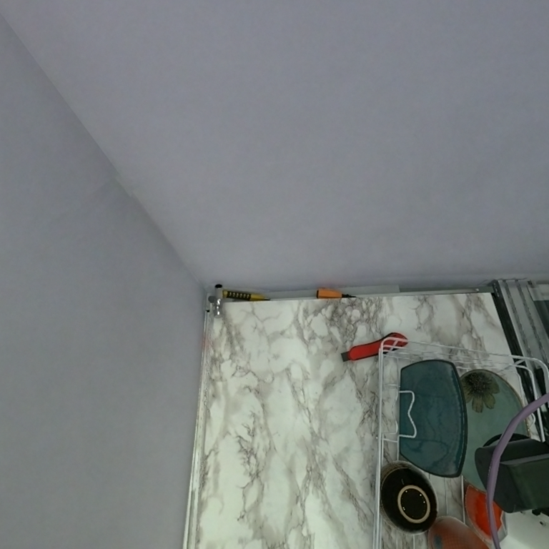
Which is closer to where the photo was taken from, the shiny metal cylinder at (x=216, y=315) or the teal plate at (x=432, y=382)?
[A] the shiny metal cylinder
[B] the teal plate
[B] the teal plate
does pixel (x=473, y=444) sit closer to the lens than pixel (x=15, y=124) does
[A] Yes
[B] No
[B] No
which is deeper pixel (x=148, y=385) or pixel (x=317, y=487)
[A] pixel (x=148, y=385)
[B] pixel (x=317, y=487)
[B] pixel (x=317, y=487)
